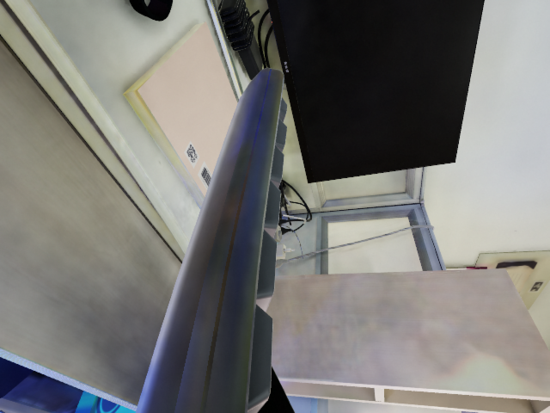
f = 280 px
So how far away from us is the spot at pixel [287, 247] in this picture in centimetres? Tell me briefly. 84.2 cm from the camera.
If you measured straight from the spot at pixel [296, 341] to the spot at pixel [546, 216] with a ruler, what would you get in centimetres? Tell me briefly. Just about 90.0 cm.
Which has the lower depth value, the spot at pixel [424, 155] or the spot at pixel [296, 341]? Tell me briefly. Should be the spot at pixel [296, 341].
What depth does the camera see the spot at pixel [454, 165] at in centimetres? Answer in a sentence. The spot at pixel [454, 165] sits about 78.6 cm away.
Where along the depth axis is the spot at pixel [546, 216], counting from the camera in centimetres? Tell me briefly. 86.3 cm from the camera.
